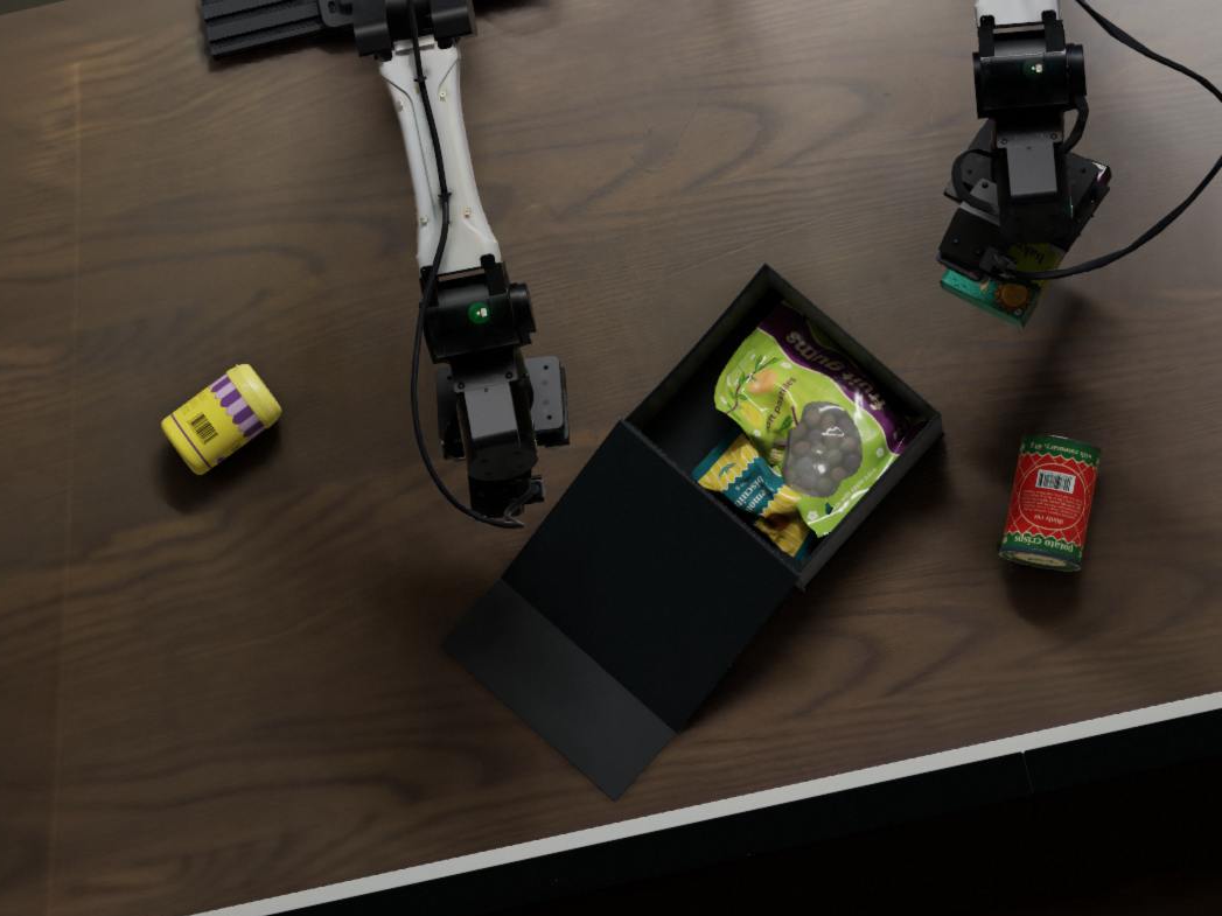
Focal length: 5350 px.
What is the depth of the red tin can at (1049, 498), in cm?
466.6
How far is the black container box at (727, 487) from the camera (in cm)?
454.5
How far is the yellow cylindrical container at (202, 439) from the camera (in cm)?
452.3
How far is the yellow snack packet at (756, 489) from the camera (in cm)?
452.4
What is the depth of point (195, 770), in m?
4.545
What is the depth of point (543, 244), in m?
4.583
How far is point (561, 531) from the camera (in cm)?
450.9
